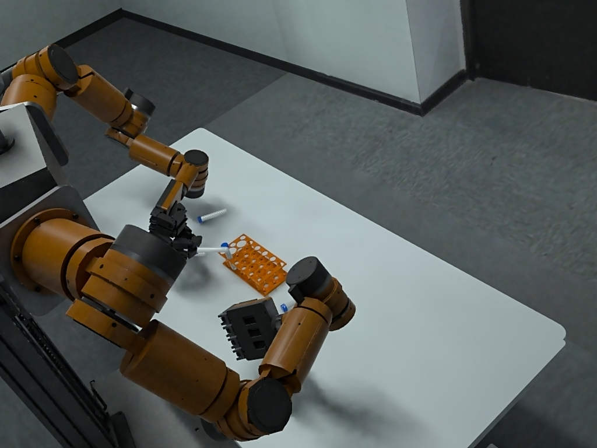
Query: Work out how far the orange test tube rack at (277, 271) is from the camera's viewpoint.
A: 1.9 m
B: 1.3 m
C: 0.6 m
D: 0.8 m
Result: A: 1.9 m
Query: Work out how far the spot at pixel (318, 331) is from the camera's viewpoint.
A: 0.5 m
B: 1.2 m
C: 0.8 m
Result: B: 1.2 m
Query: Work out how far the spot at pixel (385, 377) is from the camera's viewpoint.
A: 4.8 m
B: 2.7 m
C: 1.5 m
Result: C: 1.5 m
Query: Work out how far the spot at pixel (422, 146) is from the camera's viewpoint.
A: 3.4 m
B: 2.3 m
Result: A: 3.4 m
